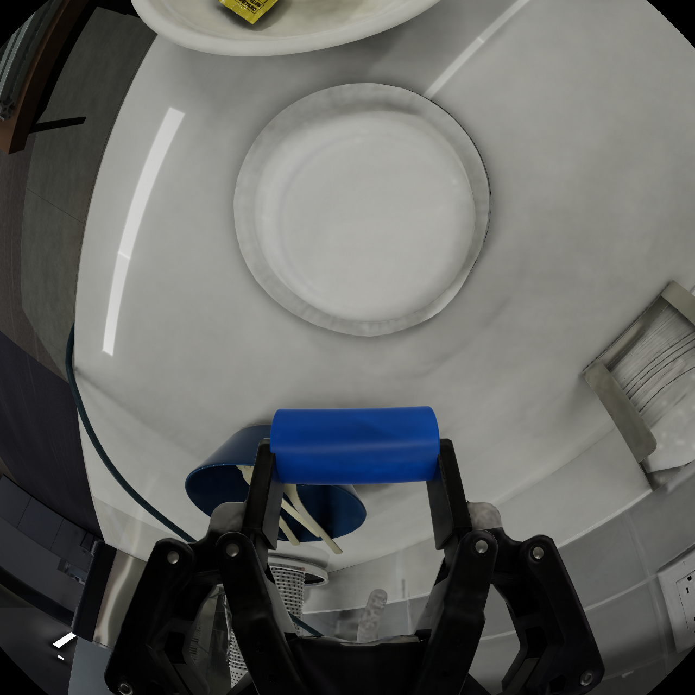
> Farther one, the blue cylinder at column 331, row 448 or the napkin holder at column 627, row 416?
the napkin holder
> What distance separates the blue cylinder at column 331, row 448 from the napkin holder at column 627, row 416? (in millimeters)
approx. 246 millimeters
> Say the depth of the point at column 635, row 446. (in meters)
approx. 0.164 meters
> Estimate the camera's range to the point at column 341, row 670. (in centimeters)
approx. 4.9 centimeters
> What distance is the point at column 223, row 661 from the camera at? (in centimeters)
approx. 79.0 centimeters
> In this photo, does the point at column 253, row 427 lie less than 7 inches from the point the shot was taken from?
no
